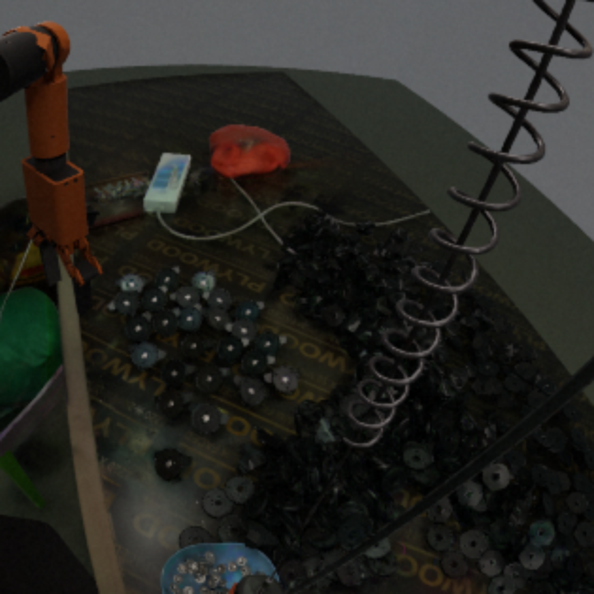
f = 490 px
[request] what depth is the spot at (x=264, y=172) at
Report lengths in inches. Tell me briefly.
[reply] 48.0 in or so.
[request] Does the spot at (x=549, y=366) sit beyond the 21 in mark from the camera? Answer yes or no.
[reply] Yes.
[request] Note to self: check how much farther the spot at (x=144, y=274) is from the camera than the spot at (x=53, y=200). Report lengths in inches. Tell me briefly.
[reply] By about 16.8 in.
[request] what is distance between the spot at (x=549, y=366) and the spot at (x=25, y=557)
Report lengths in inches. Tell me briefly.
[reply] 44.5 in
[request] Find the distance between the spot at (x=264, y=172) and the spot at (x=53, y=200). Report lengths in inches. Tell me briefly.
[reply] Somewhere around 31.7 in.
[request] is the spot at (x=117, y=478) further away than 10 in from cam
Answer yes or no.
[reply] Yes.
